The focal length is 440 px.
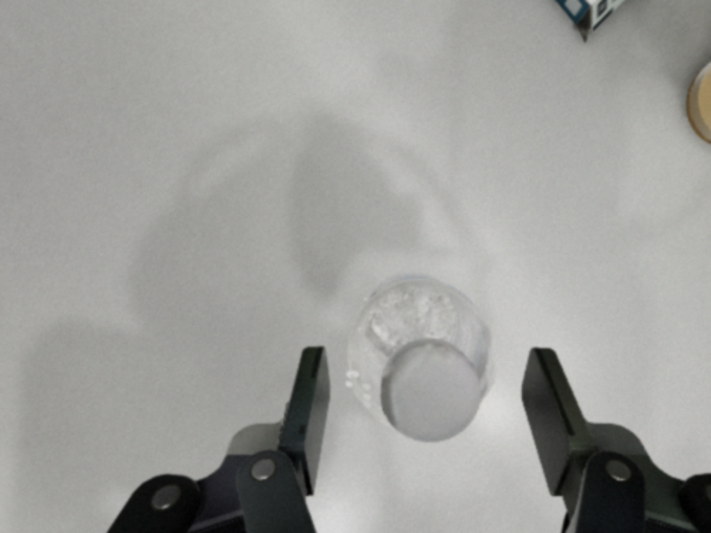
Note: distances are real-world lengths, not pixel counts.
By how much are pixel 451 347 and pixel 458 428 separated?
0.02 metres

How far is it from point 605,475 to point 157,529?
0.09 m

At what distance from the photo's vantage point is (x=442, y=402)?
12.1cm

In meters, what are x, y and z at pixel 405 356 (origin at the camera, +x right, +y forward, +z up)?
(0.015, 0.122, -0.027)

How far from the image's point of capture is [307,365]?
0.403ft

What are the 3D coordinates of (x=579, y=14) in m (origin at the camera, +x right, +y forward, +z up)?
(0.152, 0.299, 0.165)

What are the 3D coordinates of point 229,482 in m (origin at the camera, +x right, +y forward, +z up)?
(-0.027, 0.096, -0.049)

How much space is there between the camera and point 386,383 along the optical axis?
12.2 centimetres

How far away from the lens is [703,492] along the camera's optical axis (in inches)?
3.09

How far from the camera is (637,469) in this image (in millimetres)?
84

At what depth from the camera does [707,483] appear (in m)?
0.08

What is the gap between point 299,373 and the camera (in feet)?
0.40

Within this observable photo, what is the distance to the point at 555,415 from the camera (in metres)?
0.10

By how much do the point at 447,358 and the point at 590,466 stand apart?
4.5cm

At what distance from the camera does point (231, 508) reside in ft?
0.30
